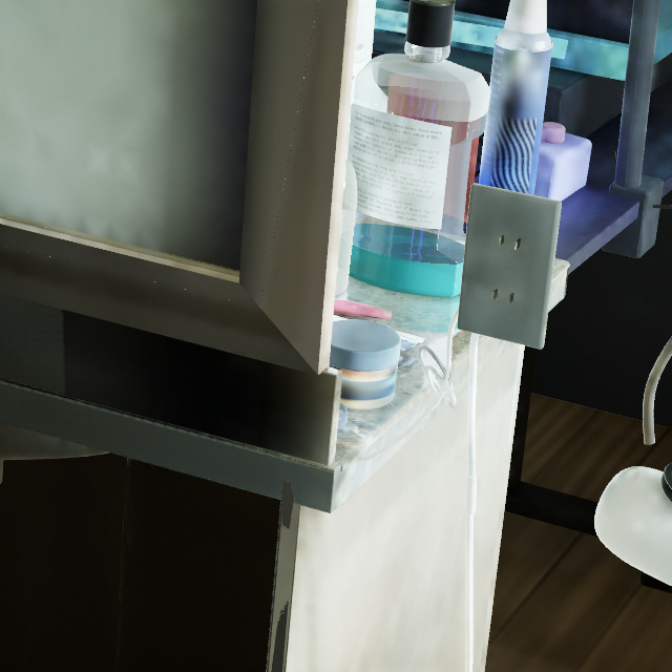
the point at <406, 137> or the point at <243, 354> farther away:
the point at <406, 137>
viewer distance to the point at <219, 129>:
1.90 m
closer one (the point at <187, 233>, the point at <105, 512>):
the point at <187, 233>
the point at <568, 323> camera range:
4.14 m
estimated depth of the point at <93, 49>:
1.92 m
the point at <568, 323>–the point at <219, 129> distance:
2.29 m
